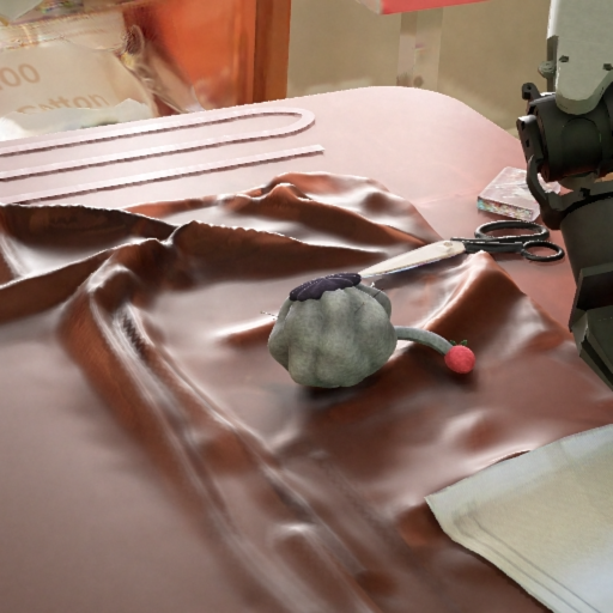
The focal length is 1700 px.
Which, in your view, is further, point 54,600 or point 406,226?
point 406,226

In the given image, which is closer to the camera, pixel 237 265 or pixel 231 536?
pixel 231 536

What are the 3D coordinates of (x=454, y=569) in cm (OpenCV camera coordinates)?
(9.2, 16.3, 105.5)

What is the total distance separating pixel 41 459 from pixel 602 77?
0.455m

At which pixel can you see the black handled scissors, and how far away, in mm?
(389, 267), 1382 mm

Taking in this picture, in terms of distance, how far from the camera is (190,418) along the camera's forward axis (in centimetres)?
117.7

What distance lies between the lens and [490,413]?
1214 millimetres

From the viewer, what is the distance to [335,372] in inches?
47.27

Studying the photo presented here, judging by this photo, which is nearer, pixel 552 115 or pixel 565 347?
pixel 552 115

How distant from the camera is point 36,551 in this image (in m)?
1.051

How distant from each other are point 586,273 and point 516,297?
10.89 inches

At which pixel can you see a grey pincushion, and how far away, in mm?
(332,344), 1185 mm

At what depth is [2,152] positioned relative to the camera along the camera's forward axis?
1559 millimetres

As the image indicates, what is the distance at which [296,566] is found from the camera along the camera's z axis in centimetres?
104.8

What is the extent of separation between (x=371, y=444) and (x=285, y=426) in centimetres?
6.3

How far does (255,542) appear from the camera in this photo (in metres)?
1.070

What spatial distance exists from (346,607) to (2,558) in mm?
214

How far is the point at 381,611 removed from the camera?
3.316 ft

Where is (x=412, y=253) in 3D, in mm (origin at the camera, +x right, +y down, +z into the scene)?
(88, -44, 1408)

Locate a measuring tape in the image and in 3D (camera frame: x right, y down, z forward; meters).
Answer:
(301,123), at (-0.005, -0.177, 1.652)
